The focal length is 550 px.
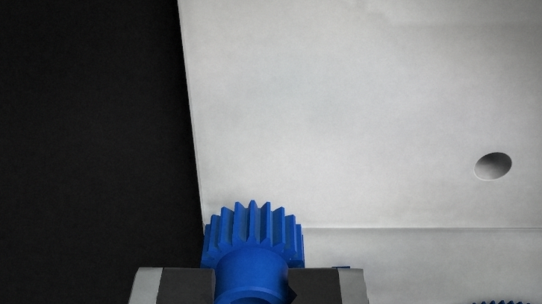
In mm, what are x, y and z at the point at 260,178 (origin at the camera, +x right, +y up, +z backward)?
(-3, -7, -142)

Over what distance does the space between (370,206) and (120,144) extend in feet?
0.244

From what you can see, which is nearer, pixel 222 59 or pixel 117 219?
pixel 222 59

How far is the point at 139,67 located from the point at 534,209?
4.41 inches

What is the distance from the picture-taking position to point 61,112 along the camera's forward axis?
0.512 feet

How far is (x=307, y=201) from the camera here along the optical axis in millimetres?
147

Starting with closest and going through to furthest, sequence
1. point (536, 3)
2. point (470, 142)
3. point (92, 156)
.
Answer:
point (536, 3)
point (470, 142)
point (92, 156)

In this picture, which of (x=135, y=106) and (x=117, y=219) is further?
(x=117, y=219)

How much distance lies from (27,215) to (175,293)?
10.2cm

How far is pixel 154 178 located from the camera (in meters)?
0.171

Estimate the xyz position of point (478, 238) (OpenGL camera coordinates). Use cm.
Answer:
(6.6, -2.8, -17.5)

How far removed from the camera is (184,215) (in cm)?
18.1

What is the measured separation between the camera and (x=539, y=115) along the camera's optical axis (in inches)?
5.10

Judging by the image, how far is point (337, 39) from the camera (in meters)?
0.118

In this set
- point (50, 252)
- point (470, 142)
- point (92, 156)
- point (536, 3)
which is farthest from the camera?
point (50, 252)

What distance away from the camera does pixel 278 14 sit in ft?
0.376

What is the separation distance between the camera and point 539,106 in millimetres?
128

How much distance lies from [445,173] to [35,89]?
112 millimetres

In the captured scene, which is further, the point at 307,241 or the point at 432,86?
the point at 307,241

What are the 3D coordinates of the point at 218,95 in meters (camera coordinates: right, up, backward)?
(-0.012, 0.013, -0.127)

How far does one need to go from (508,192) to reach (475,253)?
0.137 feet

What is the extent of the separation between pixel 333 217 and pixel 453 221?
3.3 centimetres

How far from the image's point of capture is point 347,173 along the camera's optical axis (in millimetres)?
141
